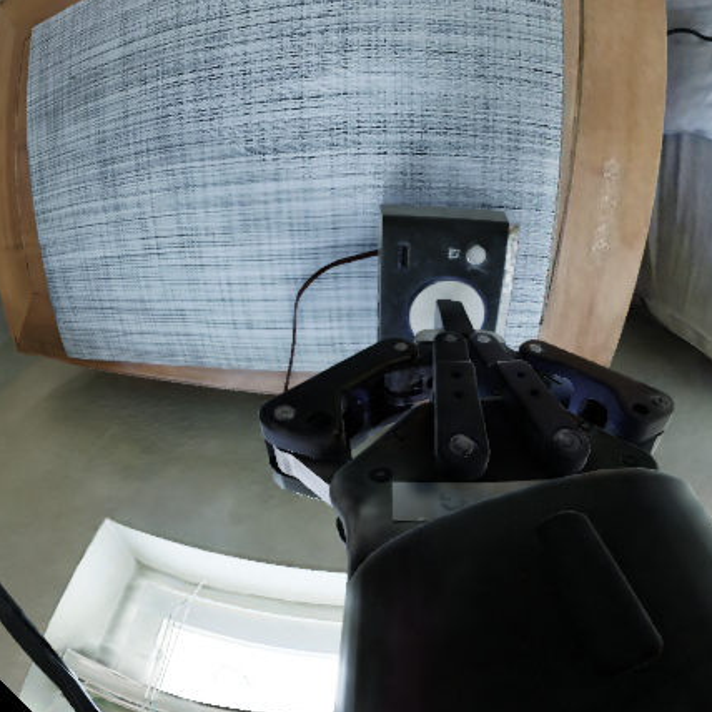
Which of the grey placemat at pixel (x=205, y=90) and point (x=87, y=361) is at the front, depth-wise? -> the grey placemat at pixel (x=205, y=90)
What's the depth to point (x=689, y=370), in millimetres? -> 490 millimetres
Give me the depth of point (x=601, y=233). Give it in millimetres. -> 216 millimetres
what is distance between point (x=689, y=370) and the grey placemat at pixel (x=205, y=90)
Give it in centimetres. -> 80.9 centimetres
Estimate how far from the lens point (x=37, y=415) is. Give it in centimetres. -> 34.9 centimetres
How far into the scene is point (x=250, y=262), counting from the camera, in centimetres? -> 24.9 centimetres
